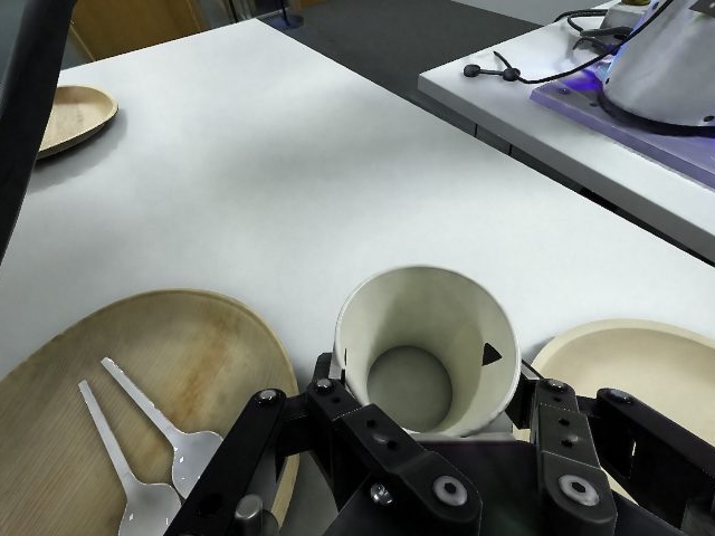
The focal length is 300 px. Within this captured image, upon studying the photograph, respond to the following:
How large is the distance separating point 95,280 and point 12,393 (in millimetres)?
120

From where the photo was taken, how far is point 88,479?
220mm

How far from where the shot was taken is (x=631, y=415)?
94mm

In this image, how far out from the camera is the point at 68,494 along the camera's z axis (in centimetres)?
21.5

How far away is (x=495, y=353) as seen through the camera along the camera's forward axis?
0.140 m

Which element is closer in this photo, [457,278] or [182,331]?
[457,278]

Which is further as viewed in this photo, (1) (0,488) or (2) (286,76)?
(2) (286,76)

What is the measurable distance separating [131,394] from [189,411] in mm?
47

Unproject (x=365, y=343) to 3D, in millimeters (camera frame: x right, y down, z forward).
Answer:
(6, 45, 181)

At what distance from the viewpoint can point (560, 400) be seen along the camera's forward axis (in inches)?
3.98

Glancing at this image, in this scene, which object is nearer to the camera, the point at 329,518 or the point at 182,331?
the point at 329,518

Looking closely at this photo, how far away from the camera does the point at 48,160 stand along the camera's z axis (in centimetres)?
47.2

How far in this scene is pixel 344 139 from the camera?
0.458 metres

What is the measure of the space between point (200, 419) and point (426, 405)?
175 mm

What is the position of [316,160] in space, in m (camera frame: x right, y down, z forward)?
(-0.056, -0.153, 0.431)

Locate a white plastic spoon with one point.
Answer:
(153, 498)

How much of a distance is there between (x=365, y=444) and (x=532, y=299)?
26.5 cm

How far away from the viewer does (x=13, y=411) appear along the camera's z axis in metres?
0.243
